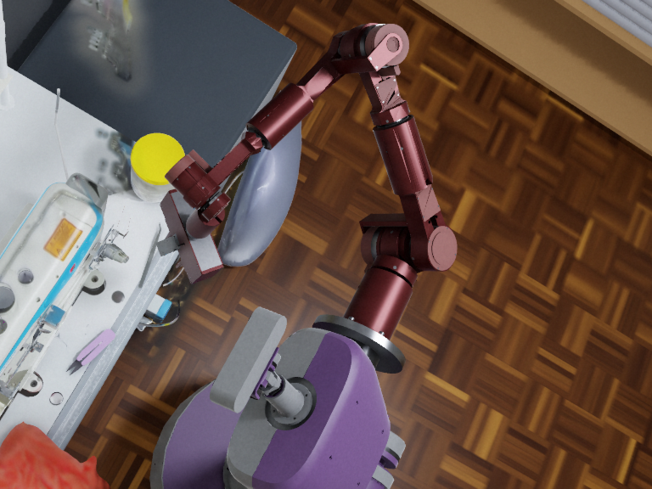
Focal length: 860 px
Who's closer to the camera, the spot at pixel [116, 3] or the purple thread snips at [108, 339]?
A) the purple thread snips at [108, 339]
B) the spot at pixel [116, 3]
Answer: A)
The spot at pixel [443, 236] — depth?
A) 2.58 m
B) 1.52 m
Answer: B)
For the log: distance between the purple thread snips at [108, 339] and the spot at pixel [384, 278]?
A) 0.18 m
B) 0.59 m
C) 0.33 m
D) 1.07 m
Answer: B)
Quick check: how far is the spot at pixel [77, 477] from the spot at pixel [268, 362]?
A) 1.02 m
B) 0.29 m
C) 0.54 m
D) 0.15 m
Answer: C)
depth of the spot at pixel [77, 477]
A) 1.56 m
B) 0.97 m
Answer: A)
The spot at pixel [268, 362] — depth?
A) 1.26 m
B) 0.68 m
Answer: A)
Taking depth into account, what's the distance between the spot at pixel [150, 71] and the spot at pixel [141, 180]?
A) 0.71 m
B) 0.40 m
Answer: B)
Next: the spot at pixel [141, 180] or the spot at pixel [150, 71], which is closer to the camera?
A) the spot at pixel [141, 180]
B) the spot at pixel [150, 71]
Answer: A)
